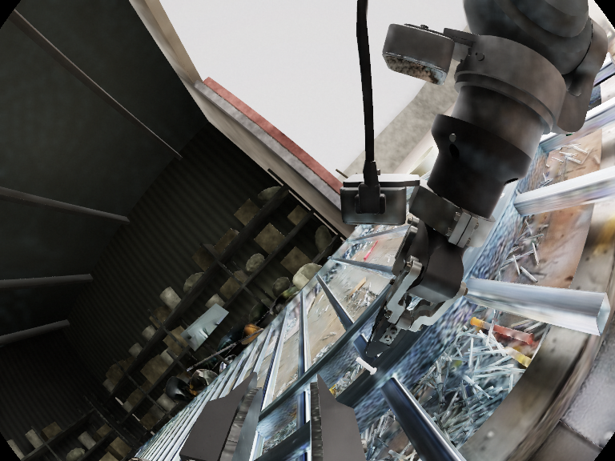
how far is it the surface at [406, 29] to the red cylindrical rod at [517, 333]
274 millimeters.

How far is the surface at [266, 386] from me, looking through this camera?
503 millimeters.

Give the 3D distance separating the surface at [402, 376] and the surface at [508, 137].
223 millimeters.

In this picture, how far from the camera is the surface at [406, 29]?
107 millimeters.

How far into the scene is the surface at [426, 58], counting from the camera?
110 millimeters.

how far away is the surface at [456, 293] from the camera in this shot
121 millimeters.

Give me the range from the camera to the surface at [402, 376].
209 millimeters.

